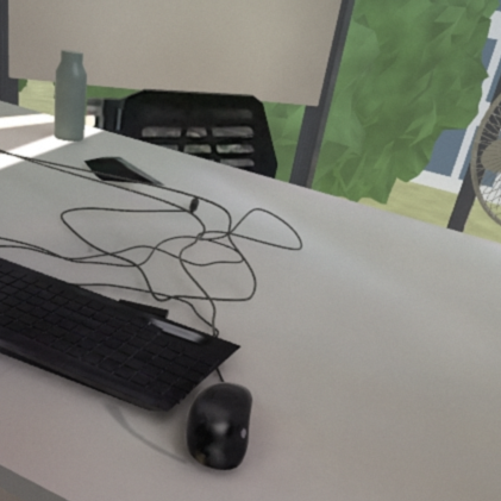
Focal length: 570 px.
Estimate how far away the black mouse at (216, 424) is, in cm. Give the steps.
Actual size: about 5.6 cm
Endpoints: (185, 422), (248, 428)
Size in pixels = sqrt((248 - 185)^2 + (428 - 422)^2) = 63 px
Distance from the camera = focal length * actual size / size in pixels = 570 * 5.6 / 63 = 50.7 cm
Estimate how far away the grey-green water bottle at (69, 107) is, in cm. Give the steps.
Actual size: about 20.0 cm
Endpoints: (69, 141), (71, 50)
Size in pixels = sqrt((71 - 69)^2 + (141 - 50)^2) = 91 px
Distance from the camera = focal length * actual size / size in pixels = 570 * 20.0 / 91 = 125.3 cm
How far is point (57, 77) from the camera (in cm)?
129.3
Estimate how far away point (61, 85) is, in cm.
129.3
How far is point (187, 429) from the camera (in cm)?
50.2
